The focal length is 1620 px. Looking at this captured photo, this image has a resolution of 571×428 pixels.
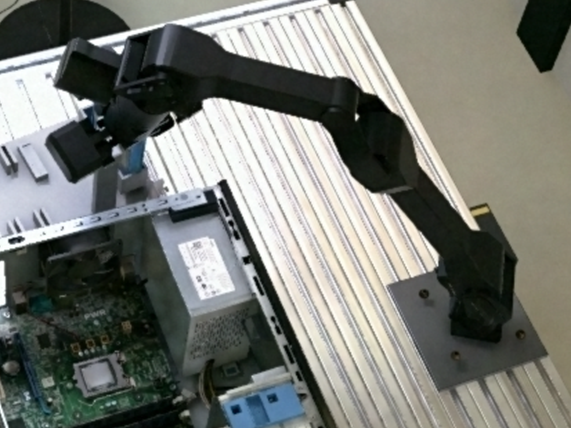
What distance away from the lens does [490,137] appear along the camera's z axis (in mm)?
3248

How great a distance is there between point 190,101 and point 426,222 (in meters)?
0.33

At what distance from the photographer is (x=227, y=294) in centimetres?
185.8

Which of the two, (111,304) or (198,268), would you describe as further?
(111,304)

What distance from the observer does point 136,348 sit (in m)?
1.97

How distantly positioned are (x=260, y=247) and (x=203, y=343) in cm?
21.9

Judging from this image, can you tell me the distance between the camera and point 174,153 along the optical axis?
7.103 feet

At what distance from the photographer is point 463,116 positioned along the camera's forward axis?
10.724 feet

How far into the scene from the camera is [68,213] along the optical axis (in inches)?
81.49

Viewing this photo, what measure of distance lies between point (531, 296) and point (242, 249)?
1.28 metres

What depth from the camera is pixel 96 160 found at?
1818 millimetres

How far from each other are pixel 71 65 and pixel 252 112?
1.756 ft

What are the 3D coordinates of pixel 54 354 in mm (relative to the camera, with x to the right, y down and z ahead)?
(-276, 168, 1948)

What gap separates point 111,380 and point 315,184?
16.41 inches

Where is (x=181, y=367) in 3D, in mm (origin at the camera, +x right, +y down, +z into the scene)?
(-124, 184, 1943)

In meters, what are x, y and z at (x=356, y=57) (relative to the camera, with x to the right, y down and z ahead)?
(0.100, -0.222, 2.281)

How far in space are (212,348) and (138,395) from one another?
0.339 feet

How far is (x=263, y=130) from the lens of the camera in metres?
2.19

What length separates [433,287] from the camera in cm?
207.8
